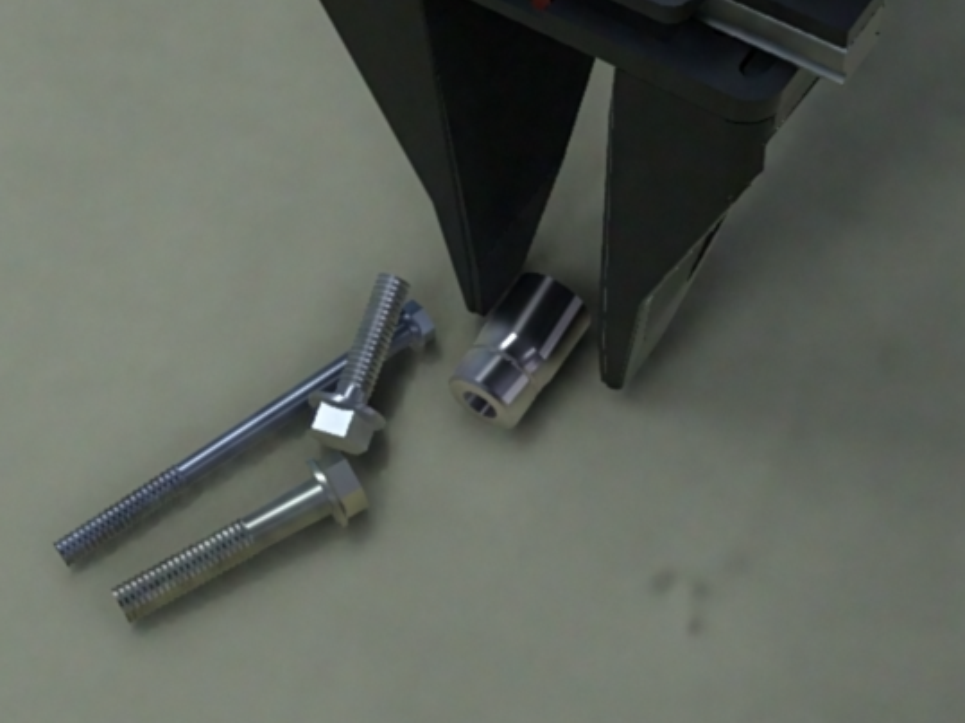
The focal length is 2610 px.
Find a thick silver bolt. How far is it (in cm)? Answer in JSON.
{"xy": [216, 553], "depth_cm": 37.6}
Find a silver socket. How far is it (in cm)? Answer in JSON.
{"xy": [531, 356], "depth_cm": 38.4}
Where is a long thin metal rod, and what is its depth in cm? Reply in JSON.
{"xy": [327, 379], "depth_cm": 39.2}
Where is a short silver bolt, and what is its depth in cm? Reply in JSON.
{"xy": [352, 429], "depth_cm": 38.3}
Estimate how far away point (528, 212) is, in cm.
39.4
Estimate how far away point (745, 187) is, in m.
0.327
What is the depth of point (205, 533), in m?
0.386
